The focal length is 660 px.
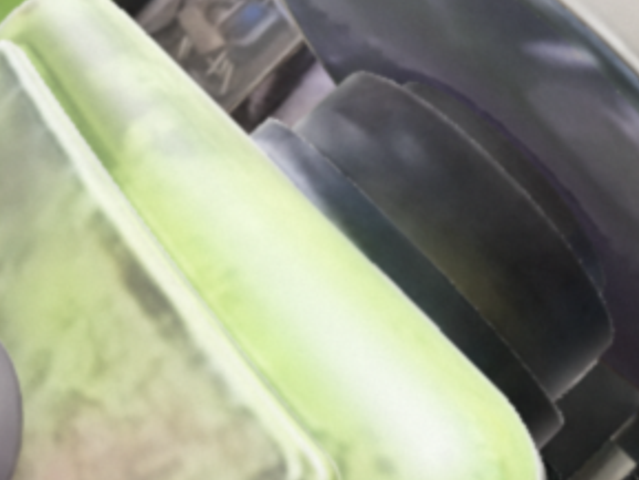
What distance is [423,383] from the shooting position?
0.195 meters

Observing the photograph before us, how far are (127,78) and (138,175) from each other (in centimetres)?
6.0

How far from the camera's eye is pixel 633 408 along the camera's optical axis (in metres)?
0.584

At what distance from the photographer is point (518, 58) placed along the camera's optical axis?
21.1cm

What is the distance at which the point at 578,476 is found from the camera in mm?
800

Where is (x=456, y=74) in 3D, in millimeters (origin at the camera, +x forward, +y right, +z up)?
(273, 57, 72)

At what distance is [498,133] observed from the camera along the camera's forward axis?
28.2cm

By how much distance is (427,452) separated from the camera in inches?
7.09

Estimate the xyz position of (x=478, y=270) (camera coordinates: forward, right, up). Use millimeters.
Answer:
(254, 62, -12)

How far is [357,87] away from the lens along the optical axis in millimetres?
306

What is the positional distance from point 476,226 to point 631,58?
108mm

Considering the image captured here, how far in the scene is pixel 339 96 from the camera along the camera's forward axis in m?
0.313

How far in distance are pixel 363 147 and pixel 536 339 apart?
10.9cm

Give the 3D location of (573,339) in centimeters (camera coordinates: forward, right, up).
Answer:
(27.4, 11.2, -4.3)

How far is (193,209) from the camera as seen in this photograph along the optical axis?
23.6cm

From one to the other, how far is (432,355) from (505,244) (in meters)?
0.070
